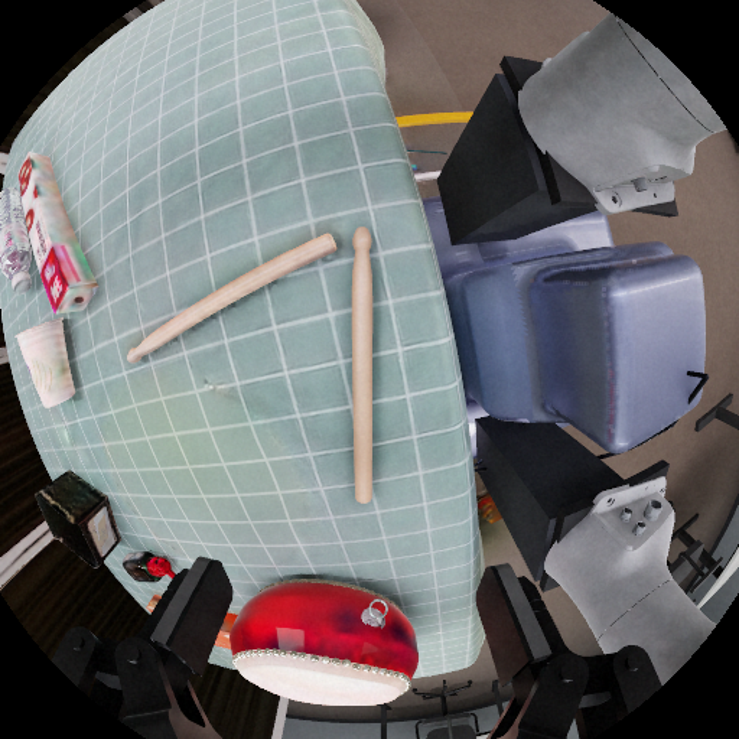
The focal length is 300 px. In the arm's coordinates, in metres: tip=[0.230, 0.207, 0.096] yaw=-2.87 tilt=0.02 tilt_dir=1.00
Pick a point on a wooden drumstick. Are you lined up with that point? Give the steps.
Wooden drumstick: pixel (363, 316)
Where the gripper would land: (365, 410)
Gap right in the image ≈ -0.001 m
Gap up in the image ≈ 0.073 m
Image right, in the arm's axes = (cos(yaw), sin(yaw)) = (cos(-2.87), sin(-2.87)) = (-0.963, -0.268)
Image up, in the arm's axes = (-sin(yaw), cos(yaw)) = (0.268, -0.963)
Move = gap right · image right + gap up · image up = -0.001 · (-0.963, -0.268) + 0.073 · (0.268, -0.963) = (0.021, -0.070) m
New position = tip + move = (0.230, 0.207) + (0.021, -0.070) = (0.251, 0.137) m
Distance to move = √(0.021² + (-0.070)²) = 0.073 m
Lined up (within 0.02 m)? 0.073 ≥ 0.02, so no
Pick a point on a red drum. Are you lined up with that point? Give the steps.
Red drum: pixel (296, 640)
Where the gripper would land: (365, 410)
Gap right in the image ≈ -0.068 m
Gap up in the image ≈ -0.224 m
Image right, in the arm's axes = (cos(yaw), sin(yaw)) = (cos(-2.87), sin(-2.87)) = (-0.963, -0.268)
Image up, in the arm's axes = (-sin(yaw), cos(yaw)) = (0.268, -0.963)
Move = gap right · image right + gap up · image up = -0.068 · (-0.963, -0.268) + (-0.224) · (0.268, -0.963) = (0.005, 0.234) m
New position = tip + move = (0.230, 0.207) + (0.005, 0.234) = (0.235, 0.441) m
Distance to move = √(0.005² + 0.234²) = 0.234 m
Lined up (within 0.02 m)? 0.234 ≥ 0.02, so no
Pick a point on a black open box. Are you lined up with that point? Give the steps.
Black open box: pixel (81, 524)
Where the gripper would land: (365, 410)
Gap right in the image ≈ -0.390 m
Gap up in the image ≈ -0.176 m
Image right, in the arm's axes = (cos(yaw), sin(yaw)) = (cos(-2.87), sin(-2.87)) = (-0.963, -0.268)
Image up, in the arm's axes = (-sin(yaw), cos(yaw)) = (0.268, -0.963)
Move = gap right · image right + gap up · image up = -0.390 · (-0.963, -0.268) + (-0.176) · (0.268, -0.963) = (0.328, 0.274) m
New position = tip + move = (0.230, 0.207) + (0.328, 0.274) = (0.558, 0.481) m
Distance to move = √(0.328² + 0.274²) = 0.427 m
Lined up (within 0.02 m)? 0.427 ≥ 0.02, so no
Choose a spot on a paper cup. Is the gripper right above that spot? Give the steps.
Paper cup: pixel (51, 355)
Where the gripper would land: (365, 410)
Gap right in the image ≈ -0.366 m
Gap up in the image ≈ 0.053 m
Image right, in the arm's axes = (cos(yaw), sin(yaw)) = (cos(-2.87), sin(-2.87)) = (-0.963, -0.268)
Image up, in the arm's axes = (-sin(yaw), cos(yaw)) = (0.268, -0.963)
Move = gap right · image right + gap up · image up = -0.366 · (-0.963, -0.268) + 0.053 · (0.268, -0.963) = (0.367, 0.047) m
New position = tip + move = (0.230, 0.207) + (0.367, 0.047) = (0.597, 0.254) m
Distance to move = √(0.367² + 0.047²) = 0.370 m
Lined up (within 0.02 m)? 0.370 ≥ 0.02, so no
